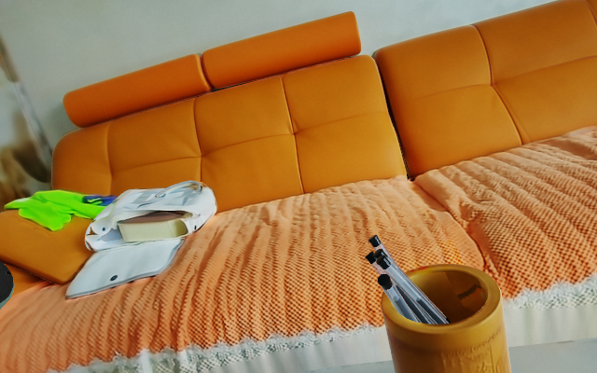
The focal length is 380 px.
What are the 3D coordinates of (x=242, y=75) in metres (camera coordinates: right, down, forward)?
(-0.220, -0.435, 1.467)

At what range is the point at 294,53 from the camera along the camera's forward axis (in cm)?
143.0

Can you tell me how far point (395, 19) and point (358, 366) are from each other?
4.738ft

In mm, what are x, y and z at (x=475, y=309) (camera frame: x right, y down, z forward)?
(161, 111, 342)

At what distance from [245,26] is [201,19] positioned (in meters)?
0.19

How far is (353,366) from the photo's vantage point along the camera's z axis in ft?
1.36

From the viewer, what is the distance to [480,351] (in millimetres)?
278

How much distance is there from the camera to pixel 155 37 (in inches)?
63.03

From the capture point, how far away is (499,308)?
0.29m

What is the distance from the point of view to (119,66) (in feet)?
5.40

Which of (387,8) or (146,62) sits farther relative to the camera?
(146,62)

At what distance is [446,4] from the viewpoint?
148.7cm

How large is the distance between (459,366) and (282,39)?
1342 mm

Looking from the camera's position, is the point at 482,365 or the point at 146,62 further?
the point at 146,62

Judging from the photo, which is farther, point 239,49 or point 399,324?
point 239,49

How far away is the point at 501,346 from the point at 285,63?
1.31 meters

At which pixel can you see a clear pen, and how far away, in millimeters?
(422,303), 313 millimeters

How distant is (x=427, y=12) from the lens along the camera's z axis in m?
1.50
